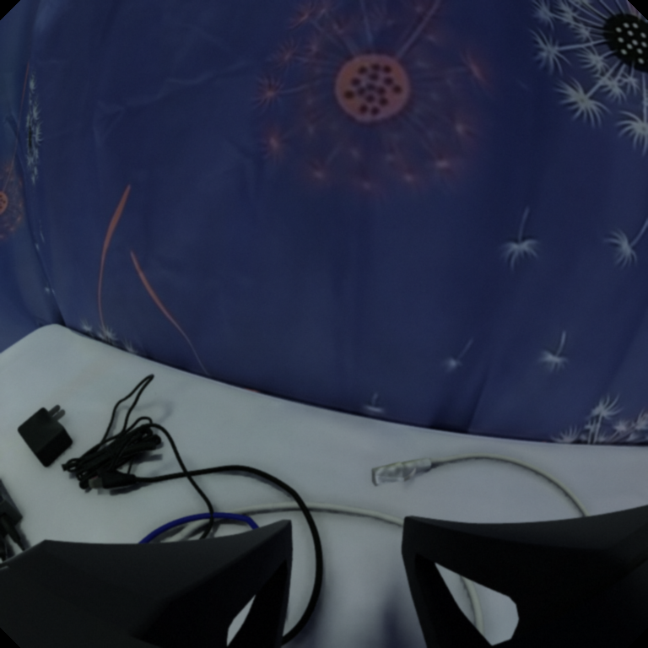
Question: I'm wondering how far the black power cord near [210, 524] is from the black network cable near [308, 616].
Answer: approx 8.2 centimeters

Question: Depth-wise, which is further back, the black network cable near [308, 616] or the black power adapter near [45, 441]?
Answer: The black power adapter is the more distant one.

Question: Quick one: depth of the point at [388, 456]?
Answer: Somewhere near 21.3 centimeters.

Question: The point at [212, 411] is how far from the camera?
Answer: 25.2 centimeters from the camera.

